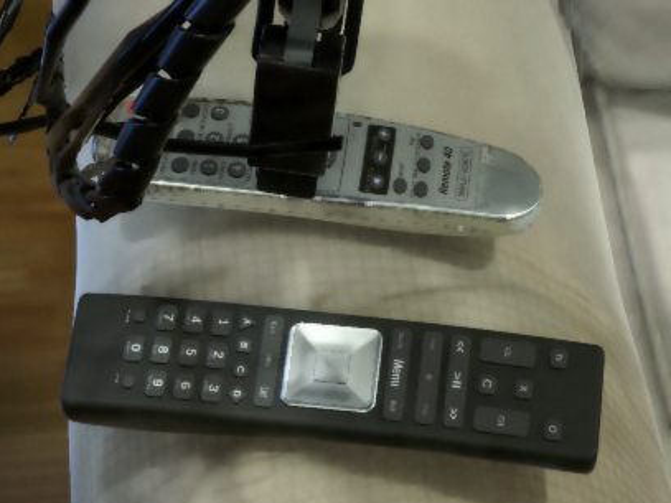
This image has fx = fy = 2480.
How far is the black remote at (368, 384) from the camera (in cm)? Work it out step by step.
Actual size ~ 18.5 cm
Endpoints: (67, 355), (601, 407)
Size in the image = sqrt((601 - 67)**2 + (407 - 355)**2) = 537 px
Depth = focal length * actual size / size in the image = 2480 * 18.5 / 537 = 85.4 cm
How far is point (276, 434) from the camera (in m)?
0.860
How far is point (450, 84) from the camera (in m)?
0.992
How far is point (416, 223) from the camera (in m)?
0.911
